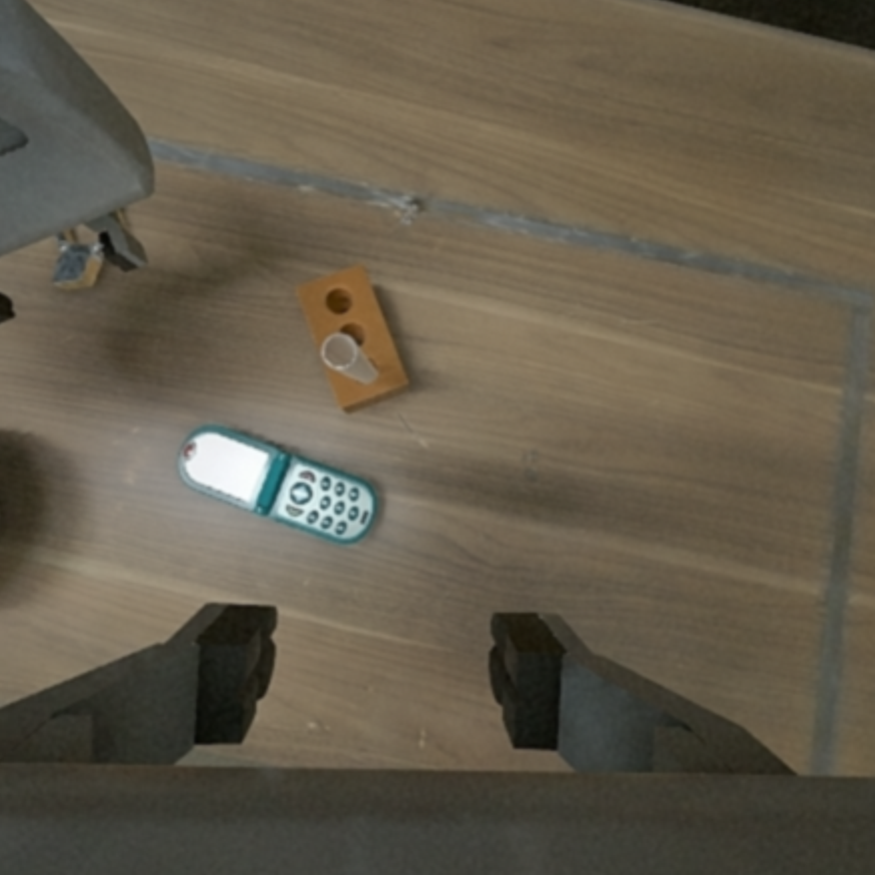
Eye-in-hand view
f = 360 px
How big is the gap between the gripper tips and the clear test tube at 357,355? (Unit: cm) 10.3 centimeters
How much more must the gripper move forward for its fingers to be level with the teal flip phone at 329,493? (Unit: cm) 19.2 centimeters
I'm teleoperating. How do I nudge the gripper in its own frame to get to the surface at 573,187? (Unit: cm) right: 16.6 centimeters, up: 26.4 centimeters and forward: 23.3 centimeters
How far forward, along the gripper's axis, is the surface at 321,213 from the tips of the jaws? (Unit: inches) 9.1 inches
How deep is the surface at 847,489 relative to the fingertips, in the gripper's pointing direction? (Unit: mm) 207 millimeters
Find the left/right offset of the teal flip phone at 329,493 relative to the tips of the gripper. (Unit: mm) left: 47 millimeters
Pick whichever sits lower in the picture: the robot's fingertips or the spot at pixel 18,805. the spot at pixel 18,805
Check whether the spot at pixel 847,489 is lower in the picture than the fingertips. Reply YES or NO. NO
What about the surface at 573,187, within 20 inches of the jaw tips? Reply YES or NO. YES
